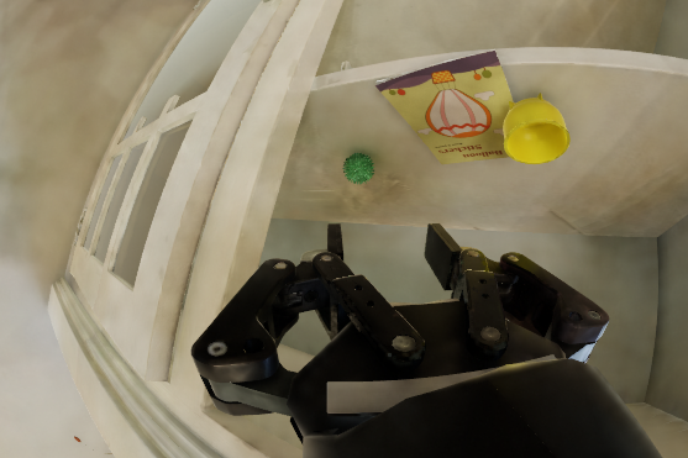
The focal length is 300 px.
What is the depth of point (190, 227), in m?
0.214
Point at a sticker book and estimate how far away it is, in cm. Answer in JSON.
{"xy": [445, 93], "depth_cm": 22.1}
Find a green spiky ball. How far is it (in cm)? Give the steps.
Pixel: (355, 164)
Edges: (343, 165), (373, 171)
Apparent span = √((373 − 343)² + (171 − 165)²) = 31 px
Actual span ≈ 3.6 cm
Depth = focal length × actual span ÷ apparent span = 300 × 3.6 ÷ 31 = 34.8 cm
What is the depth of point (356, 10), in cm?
44.3
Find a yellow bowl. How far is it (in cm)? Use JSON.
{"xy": [526, 133], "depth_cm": 22.2}
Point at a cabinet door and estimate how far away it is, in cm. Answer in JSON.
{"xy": [171, 131], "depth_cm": 32.0}
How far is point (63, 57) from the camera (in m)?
0.405
